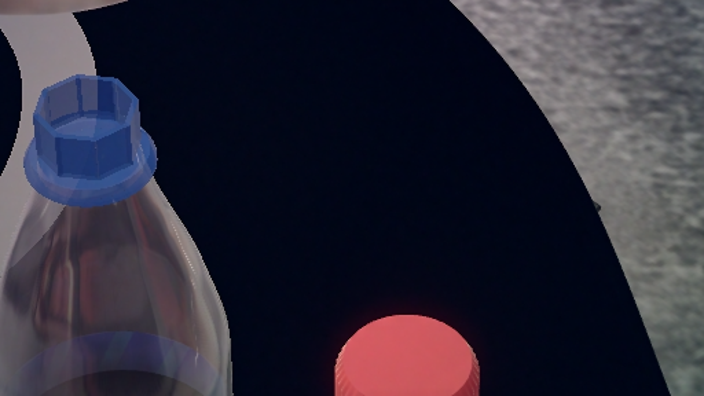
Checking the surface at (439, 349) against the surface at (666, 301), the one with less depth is the surface at (439, 349).
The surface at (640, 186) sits 1.5 meters from the camera.
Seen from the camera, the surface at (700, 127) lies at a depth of 1.6 meters.
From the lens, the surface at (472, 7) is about 1.6 meters away.
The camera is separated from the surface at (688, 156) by 1.5 meters.
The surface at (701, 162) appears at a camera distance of 1.5 meters.
